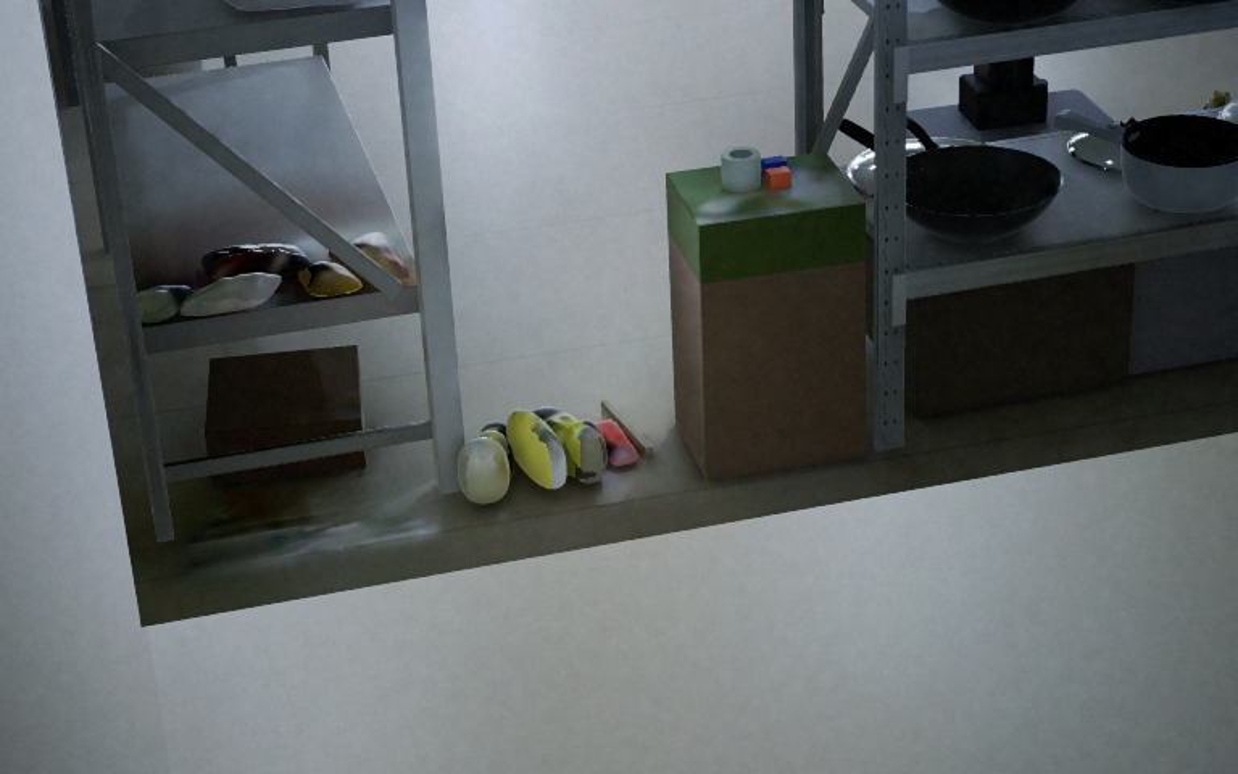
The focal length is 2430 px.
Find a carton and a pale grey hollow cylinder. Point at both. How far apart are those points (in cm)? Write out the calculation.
Carton: pixel (790, 262), depth ≈ 414.9 cm
Pale grey hollow cylinder: pixel (734, 174), depth ≈ 417.4 cm
Offset across the image ≈ 17.8 cm
Depth offset = 417.4 − 414.9 = 2.5 cm
Distance = √(offset across the image² + depth offset²) = √(17.8² + 2.5²) = 18.0 cm
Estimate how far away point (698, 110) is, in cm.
587.6
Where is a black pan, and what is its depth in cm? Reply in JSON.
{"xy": [988, 194], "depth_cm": 445.3}
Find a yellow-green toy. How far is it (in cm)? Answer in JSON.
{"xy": [558, 434], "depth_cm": 434.4}
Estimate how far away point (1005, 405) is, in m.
4.509
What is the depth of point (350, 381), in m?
4.487
